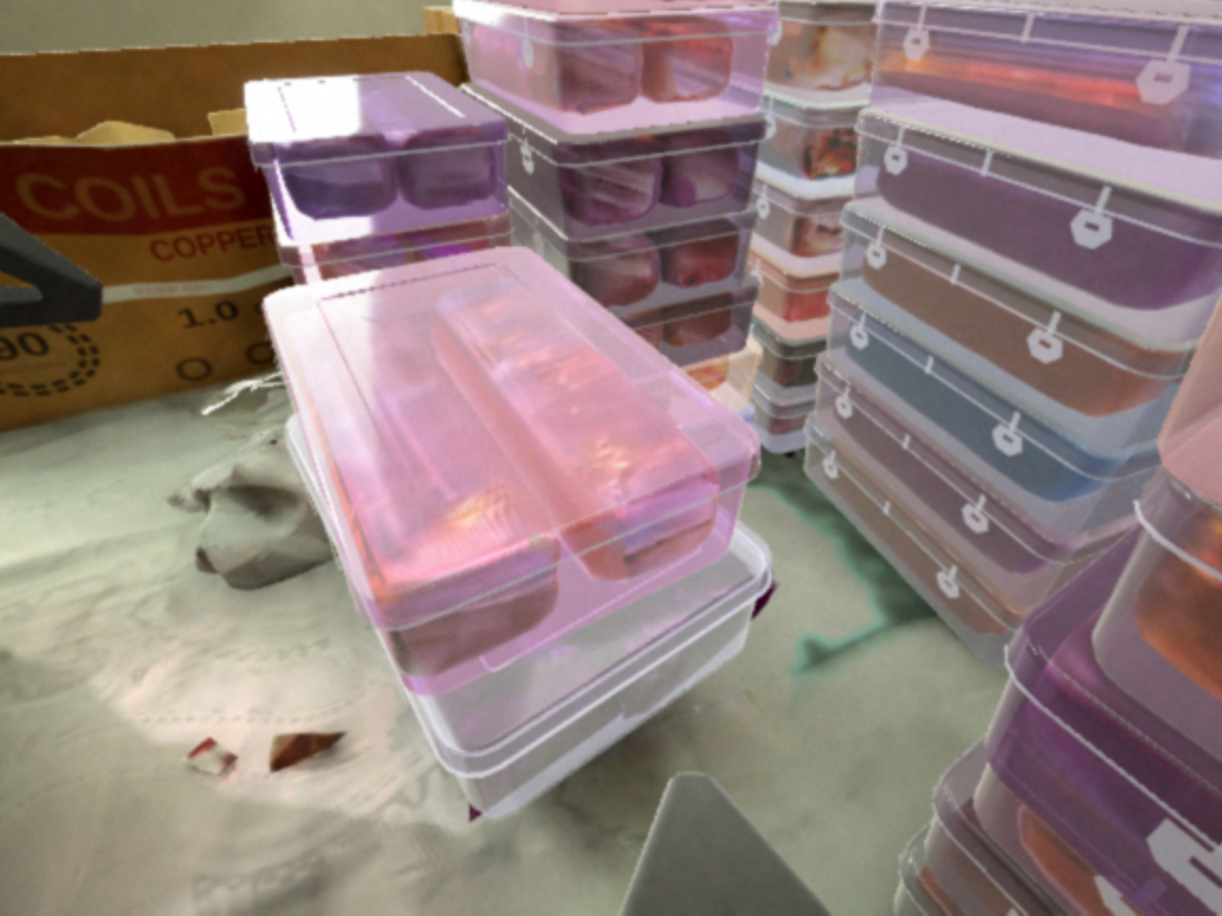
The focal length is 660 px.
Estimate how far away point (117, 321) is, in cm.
41.1
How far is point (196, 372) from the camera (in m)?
0.46
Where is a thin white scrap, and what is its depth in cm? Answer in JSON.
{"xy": [215, 404], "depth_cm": 45.9}
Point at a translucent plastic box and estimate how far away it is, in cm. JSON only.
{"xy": [572, 696], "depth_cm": 15.1}
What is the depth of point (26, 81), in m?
0.63
